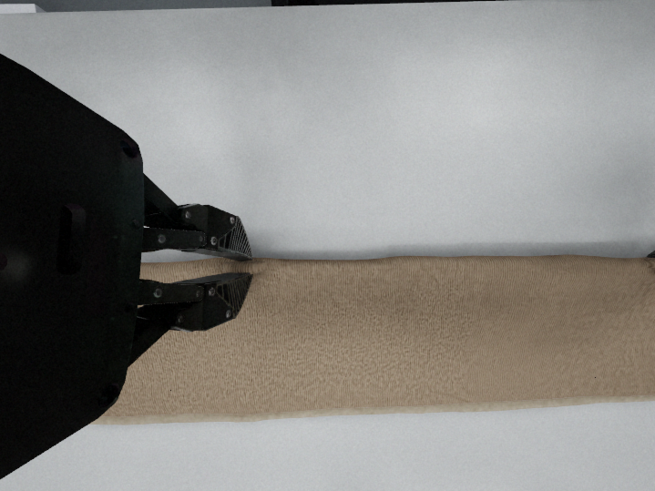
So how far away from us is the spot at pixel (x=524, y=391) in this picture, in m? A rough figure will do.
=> Around 0.25 m.
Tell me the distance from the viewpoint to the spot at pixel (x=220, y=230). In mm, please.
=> Around 135 mm.
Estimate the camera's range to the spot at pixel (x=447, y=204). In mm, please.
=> Around 210 mm.
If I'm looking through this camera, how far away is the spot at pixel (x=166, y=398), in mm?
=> Around 215 mm.
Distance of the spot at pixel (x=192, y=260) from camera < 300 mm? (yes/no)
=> Yes.
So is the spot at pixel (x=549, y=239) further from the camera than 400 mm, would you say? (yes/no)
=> No.
